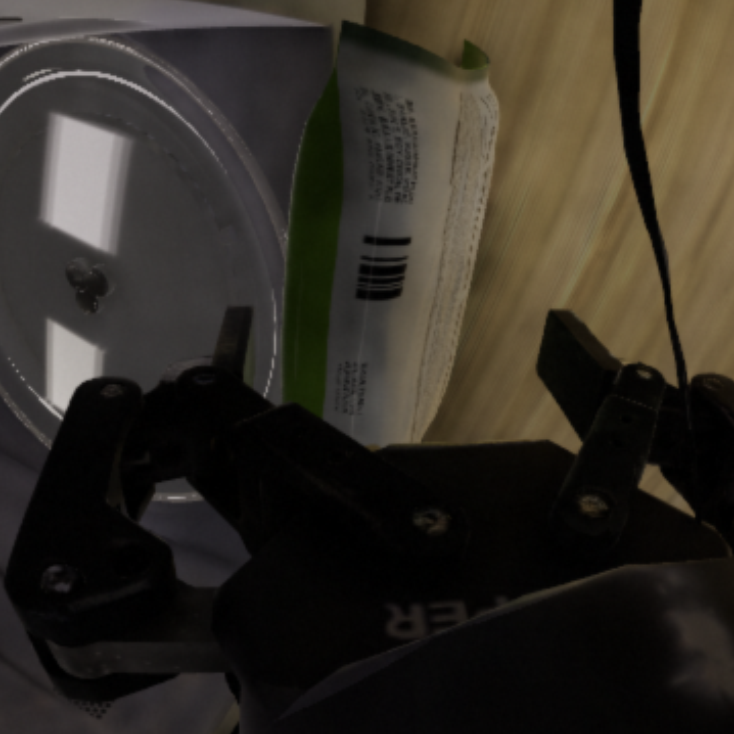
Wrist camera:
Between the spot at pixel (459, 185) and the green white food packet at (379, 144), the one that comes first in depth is the green white food packet at (379, 144).
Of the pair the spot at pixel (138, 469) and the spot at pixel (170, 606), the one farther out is the spot at pixel (138, 469).
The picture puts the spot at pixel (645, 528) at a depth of 83 millimeters.
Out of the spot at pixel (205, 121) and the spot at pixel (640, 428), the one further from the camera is the spot at pixel (205, 121).
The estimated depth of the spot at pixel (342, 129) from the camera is 116 millimeters.
